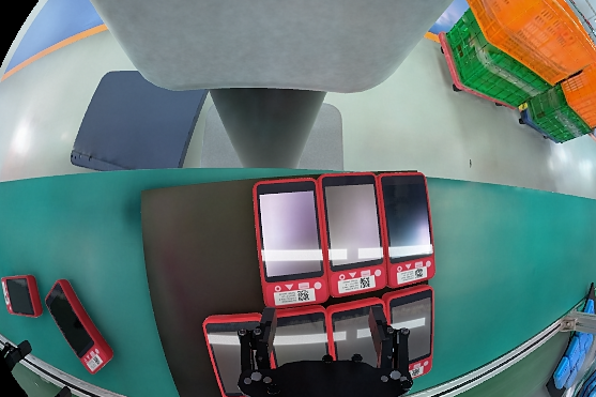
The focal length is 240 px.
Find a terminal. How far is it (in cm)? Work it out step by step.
Pixel: (296, 203)
Edges: (284, 179), (296, 305)
Size in pixels = sqrt((296 - 284)^2 + (305 - 179)^2) = 127 px
Physical size ≈ 11.9 cm
Depth = focal length * physical size / size in pixels = 240 * 11.9 / 127 = 22.5 cm
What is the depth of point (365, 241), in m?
0.23
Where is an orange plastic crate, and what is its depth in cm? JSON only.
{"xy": [513, 9], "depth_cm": 52.2}
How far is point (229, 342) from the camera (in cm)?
19.7
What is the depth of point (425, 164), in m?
1.15
